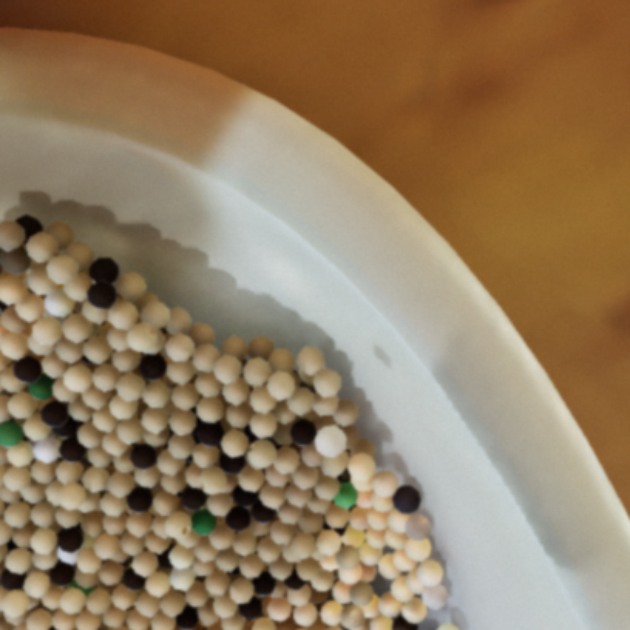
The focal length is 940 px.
<question>What's the z-distance of pixel (535, 269) from the camera? Report lengths in m.</question>
<answer>0.215 m.</answer>
<question>What's the z-distance of pixel (76, 235) from the camera? Report lengths in m.</question>
<answer>0.184 m.</answer>
<question>What's the z-distance of pixel (179, 275) from the camera? Report lengths in m.</question>
<answer>0.190 m.</answer>
<question>What's the z-distance of pixel (450, 351) from the camera? Report lengths in m.</question>
<answer>0.122 m.</answer>
<question>What's the z-distance of pixel (578, 508) from the camera? Report lengths in m.</question>
<answer>0.121 m.</answer>
<question>What's the z-distance of pixel (518, 56) from the camera? Report lengths in m.</question>
<answer>0.193 m.</answer>
